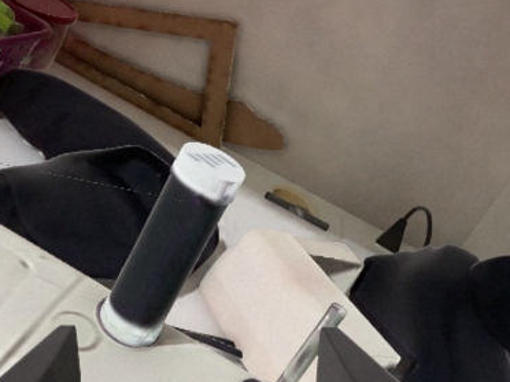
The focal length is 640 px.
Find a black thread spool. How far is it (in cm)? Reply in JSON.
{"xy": [129, 297], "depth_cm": 17.3}
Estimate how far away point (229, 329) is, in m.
0.52
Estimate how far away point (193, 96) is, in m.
0.86
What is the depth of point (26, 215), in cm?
49.0
